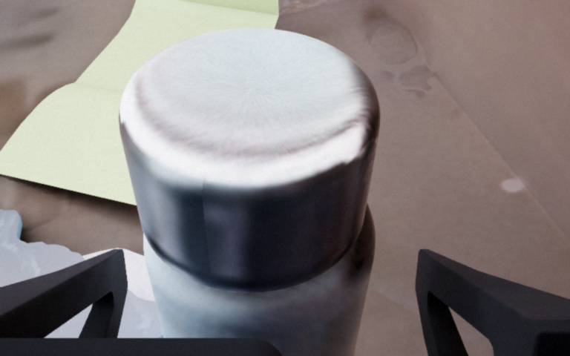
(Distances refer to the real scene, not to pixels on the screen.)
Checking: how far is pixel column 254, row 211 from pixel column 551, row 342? About 5.9 centimetres.
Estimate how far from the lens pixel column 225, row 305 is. About 14.5 centimetres.
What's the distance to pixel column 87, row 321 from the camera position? About 16.8 centimetres.
